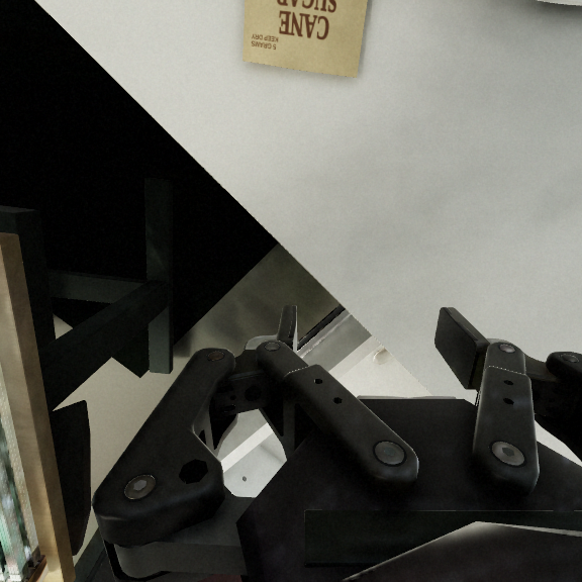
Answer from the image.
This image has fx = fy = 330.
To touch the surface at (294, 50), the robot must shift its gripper 0.035 m left, 0.128 m up and 0.049 m forward.
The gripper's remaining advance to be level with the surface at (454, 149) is 0.052 m.
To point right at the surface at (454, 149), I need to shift 0.055 m right and 0.082 m up.
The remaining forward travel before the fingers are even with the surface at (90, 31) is 0.053 m.
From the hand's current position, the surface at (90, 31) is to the left.
